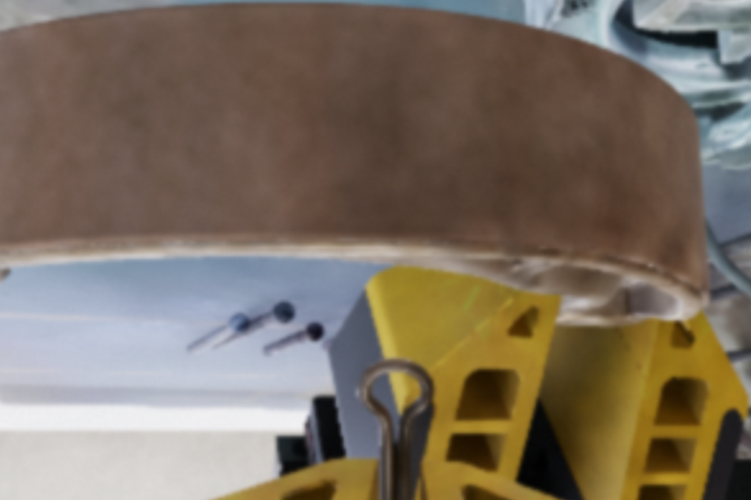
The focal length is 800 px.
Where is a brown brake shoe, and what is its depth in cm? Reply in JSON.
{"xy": [170, 96], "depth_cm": 7.6}
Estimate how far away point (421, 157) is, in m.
0.077
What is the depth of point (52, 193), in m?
0.076
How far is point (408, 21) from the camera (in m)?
0.079
